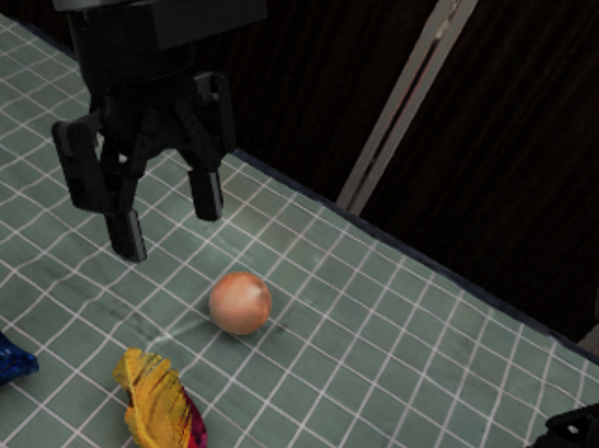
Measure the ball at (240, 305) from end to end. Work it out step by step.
True span ≈ 6.2 cm
Endpoints: (240, 271), (240, 334)
Apparent span = 334 - 271 = 63 px
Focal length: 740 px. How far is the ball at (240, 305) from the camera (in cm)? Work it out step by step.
Distance = focal length * true span / apparent span = 740 * 6.2 / 63 = 72.8 cm
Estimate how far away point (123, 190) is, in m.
0.473
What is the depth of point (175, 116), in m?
0.490
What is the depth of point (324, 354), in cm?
76.3
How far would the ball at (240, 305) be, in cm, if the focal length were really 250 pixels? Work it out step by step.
Distance = focal length * true span / apparent span = 250 * 6.2 / 63 = 24.6 cm
